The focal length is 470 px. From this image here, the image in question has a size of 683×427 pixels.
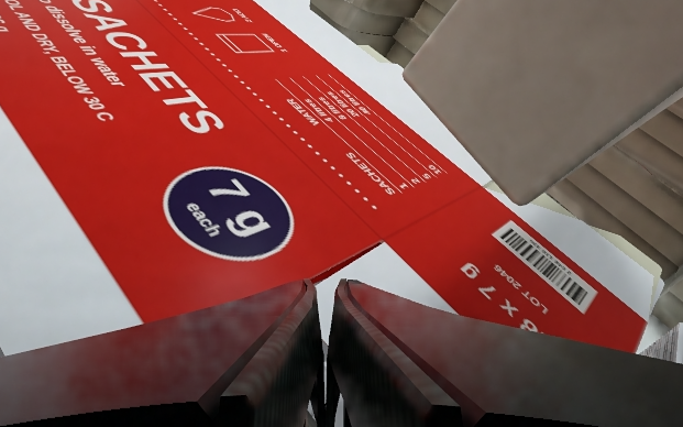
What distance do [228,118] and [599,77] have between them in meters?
0.153

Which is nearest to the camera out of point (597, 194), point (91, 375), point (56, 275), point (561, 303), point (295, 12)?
point (91, 375)

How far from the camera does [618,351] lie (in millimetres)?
26

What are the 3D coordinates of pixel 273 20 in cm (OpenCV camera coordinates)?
(-4.3, -12.1, 28.5)

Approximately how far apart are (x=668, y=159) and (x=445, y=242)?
0.304 m

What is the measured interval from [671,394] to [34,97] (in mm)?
181

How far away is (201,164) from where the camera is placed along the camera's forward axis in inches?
6.33

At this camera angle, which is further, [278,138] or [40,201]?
[278,138]

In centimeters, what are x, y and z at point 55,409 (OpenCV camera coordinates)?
(-0.9, 0.6, 1.5)

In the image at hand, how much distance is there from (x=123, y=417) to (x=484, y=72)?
2.50 inches

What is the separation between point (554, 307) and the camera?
0.185 metres

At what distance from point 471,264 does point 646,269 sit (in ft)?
0.393

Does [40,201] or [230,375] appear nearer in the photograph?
[230,375]

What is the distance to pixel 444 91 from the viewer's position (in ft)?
0.237

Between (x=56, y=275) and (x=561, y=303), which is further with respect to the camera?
(x=561, y=303)

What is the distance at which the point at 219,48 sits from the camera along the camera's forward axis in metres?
0.229

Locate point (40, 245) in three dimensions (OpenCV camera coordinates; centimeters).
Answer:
(-7.6, 0.8, 11.4)

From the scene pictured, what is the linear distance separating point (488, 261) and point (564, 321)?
3.4cm

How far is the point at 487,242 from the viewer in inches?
7.83

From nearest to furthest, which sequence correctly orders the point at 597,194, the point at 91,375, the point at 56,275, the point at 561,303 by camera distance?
the point at 91,375 → the point at 56,275 → the point at 561,303 → the point at 597,194

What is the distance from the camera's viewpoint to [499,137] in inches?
2.71

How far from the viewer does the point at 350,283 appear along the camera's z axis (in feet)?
0.226

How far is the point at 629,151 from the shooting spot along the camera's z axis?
404 millimetres
